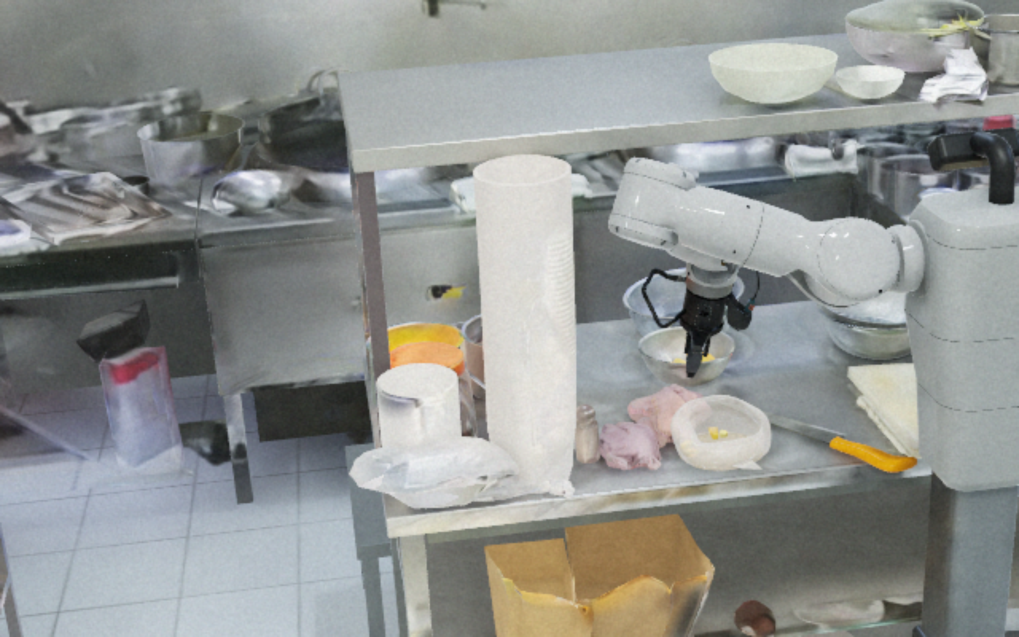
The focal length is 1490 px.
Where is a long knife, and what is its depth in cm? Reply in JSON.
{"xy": [831, 440], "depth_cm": 245.5}
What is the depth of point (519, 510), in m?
2.348
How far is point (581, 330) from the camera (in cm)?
297.5
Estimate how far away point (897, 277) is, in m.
2.055
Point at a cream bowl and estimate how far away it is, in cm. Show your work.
Position in the image: (766, 62)
Opposite edges: (713, 73), (832, 73)
Span in pixels = 832 - 713 = 119 px
Actual span ~ 18.7 cm
Depth = focal length * actual span / span in pixels = 1490 * 18.7 / 119 = 234.1 cm
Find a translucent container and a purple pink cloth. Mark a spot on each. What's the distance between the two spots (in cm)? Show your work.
Translucent container: at (685, 425), depth ~ 244.1 cm
Purple pink cloth: at (637, 446), depth ~ 242.7 cm
Difference in the image plane ~ 8.6 cm
Depth difference = 244.1 - 242.7 = 1.4 cm
Total distance = sqrt(difference in the image plane**2 + depth difference**2) = sqrt(8.6**2 + 1.4**2) = 8.7 cm
